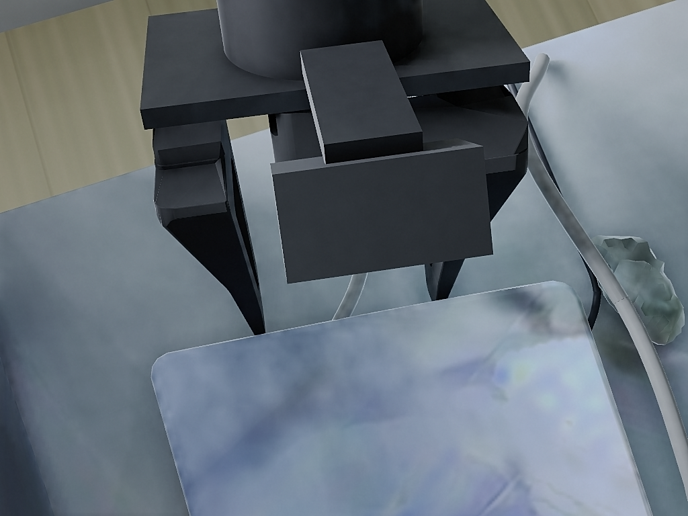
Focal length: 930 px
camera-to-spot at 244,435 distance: 29 cm
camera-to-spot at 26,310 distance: 34 cm
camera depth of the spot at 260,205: 36 cm
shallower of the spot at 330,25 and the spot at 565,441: The spot at 330,25
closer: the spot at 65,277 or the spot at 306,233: The spot at 306,233
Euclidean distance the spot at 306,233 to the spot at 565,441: 15 cm
